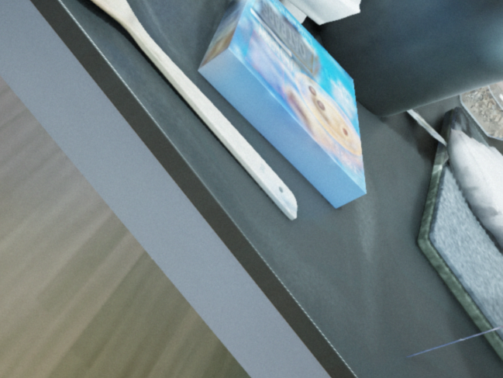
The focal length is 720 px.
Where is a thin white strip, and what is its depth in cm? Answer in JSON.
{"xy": [427, 127], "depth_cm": 93.9}
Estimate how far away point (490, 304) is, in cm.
82.3
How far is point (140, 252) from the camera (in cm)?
159.7
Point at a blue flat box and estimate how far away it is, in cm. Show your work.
Position in the image: (260, 56)
Endpoints: (222, 18), (363, 169)
Span in pixels = √((363 − 222)² + (169 − 18)²) = 207 px
Actual span ≈ 19.6 cm
Distance = focal length × actual span ÷ span in pixels = 720 × 19.6 ÷ 207 = 68.2 cm
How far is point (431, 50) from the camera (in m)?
0.763
